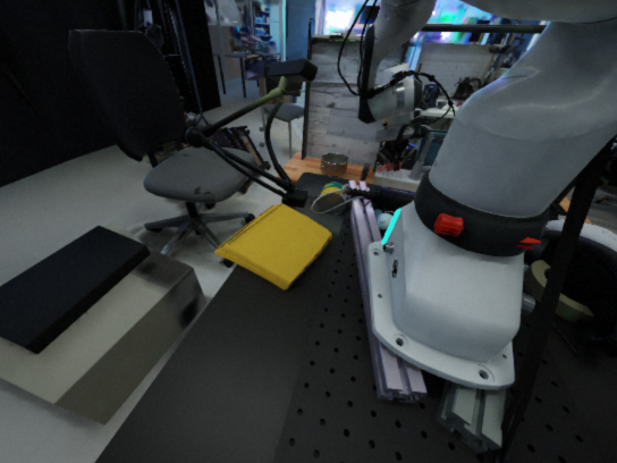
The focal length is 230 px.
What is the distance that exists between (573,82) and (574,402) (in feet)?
1.162

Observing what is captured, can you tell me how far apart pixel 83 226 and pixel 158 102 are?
3.542 ft

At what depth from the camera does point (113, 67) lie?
33.96 inches

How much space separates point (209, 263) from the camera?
4.298 feet

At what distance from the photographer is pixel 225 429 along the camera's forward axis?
0.249 meters

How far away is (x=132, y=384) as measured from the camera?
0.819 metres

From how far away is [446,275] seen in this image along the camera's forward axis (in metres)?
0.244

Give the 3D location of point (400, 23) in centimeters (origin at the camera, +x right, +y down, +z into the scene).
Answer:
(18.9, -44.0, 47.9)

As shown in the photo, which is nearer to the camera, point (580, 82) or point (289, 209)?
point (580, 82)

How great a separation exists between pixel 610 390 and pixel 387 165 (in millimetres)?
796

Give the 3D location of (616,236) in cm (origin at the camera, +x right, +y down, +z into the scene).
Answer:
(47.3, 0.5, 39.4)

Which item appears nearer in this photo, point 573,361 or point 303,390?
point 303,390

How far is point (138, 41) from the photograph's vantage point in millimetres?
933

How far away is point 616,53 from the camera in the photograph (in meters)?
0.174

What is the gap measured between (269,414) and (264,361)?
0.055m

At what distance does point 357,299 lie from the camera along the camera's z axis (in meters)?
0.368
